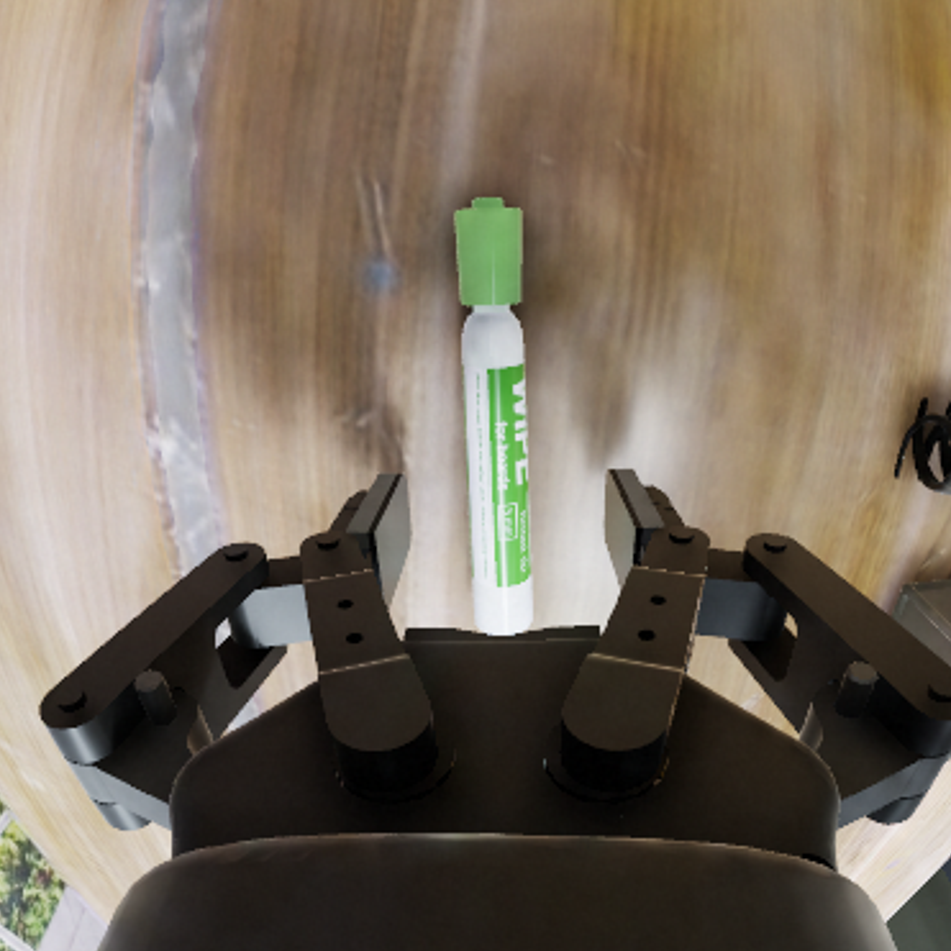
**Question:** remaining TCP advance to pixel column 944, row 178?
A: 0.140 m
B: 0.073 m
C: 0.038 m
D: 0.019 m
**Answer:** D

**Question:** In the tool frame, what's the up-or-down component of the offset to pixel column 224, row 411 from the tool axis?
A: 0.022 m down
B: 0.022 m up
**Answer:** B

**Question:** Would the hand remain short of pixel column 224, row 411 following a 0.0084 m forward move along its axis?
A: Yes
B: No
**Answer:** A

**Question:** In this wrist-cam shot, should you move up or down to point straight at pixel column 944, row 178?
A: down
B: up
**Answer:** B

**Question:** Give me the side offset to pixel column 224, row 411, measured from the fingertips.
A: 0.088 m to the right
B: 0.088 m to the left
**Answer:** B

**Question:** Which direction and how far sideways to align the fingertips with pixel column 944, row 178?
A: 0.144 m to the right
B: 0.144 m to the left
**Answer:** A

